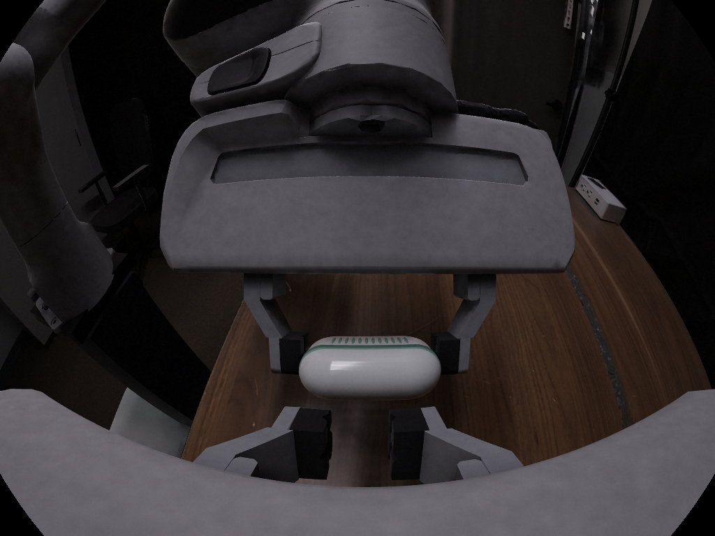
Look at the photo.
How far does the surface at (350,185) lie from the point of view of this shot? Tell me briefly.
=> Maybe 4.3 in.
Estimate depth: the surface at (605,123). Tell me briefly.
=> Estimated at 20.9 in.
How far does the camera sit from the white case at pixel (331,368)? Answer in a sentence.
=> The depth is 4.0 in.
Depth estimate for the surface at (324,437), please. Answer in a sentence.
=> That's 2.6 in.
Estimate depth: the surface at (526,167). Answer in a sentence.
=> It's about 4.3 in away.
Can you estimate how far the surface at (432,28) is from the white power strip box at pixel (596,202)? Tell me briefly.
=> Looks like 25.3 in.
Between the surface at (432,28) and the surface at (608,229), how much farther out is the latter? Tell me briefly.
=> 13.7 in.
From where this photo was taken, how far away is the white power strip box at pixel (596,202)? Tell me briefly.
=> Roughly 18.8 in from the viewpoint.
